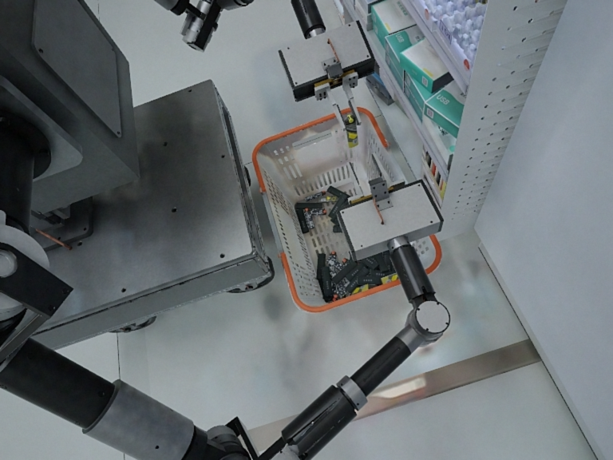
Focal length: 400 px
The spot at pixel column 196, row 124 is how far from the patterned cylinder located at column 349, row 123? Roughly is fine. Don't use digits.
forty-two centimetres

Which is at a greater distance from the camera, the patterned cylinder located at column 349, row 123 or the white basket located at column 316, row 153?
the white basket

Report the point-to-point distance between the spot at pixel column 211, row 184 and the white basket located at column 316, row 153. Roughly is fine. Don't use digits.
thirty-eight centimetres

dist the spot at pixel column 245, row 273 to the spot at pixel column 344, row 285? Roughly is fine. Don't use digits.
thirty-four centimetres

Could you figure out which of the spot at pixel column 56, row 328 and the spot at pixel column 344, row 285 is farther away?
the spot at pixel column 344, row 285

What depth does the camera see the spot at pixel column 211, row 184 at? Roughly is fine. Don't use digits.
eighty-six centimetres

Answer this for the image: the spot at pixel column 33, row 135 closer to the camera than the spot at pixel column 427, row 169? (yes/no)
yes

